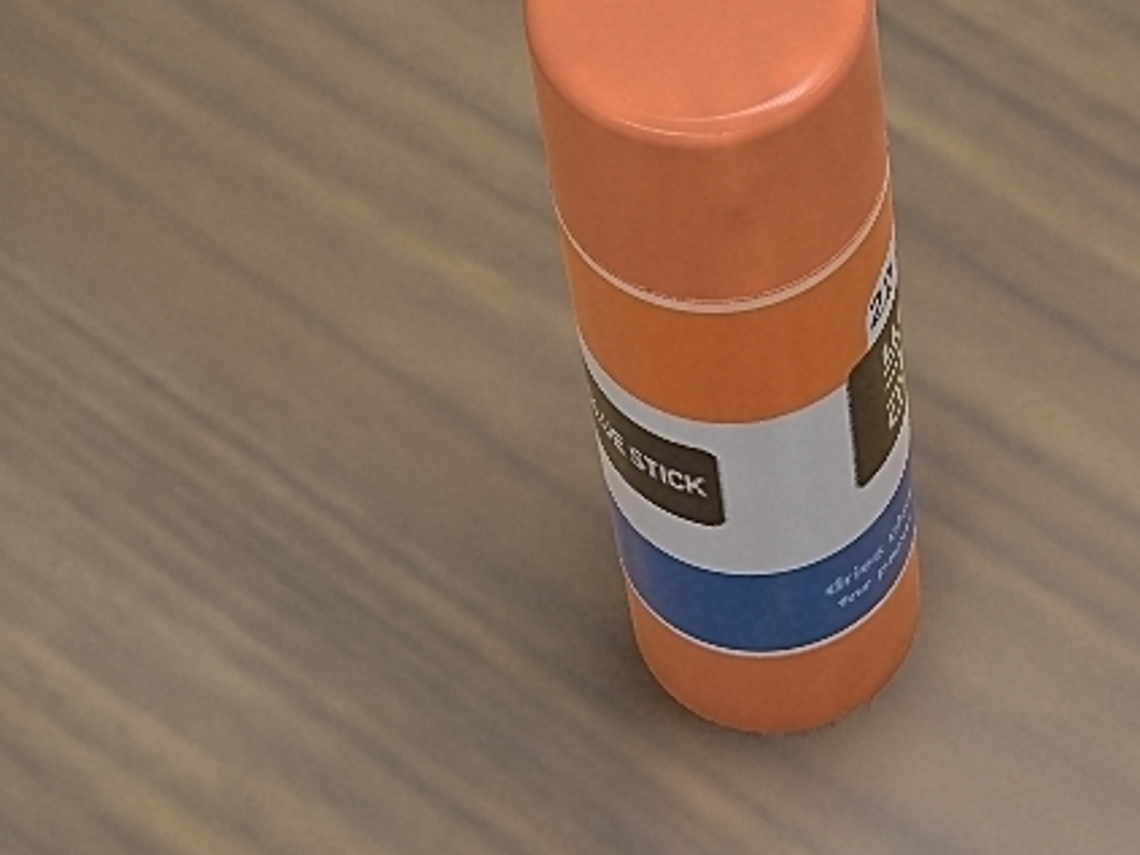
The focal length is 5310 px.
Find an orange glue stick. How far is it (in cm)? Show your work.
Pixel: (799, 594)
Edge pixels: (604, 478), (908, 429)
Size in pixels = sqrt((908 - 604)**2 + (478 - 429)**2) = 308 px
Physical size ~ 2.7 cm
Distance = focal length * physical size / size in pixels = 5310 * 2.7 / 308 = 46.5 cm
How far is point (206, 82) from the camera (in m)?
0.530
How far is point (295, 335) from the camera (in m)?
0.516
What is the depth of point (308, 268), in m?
0.519
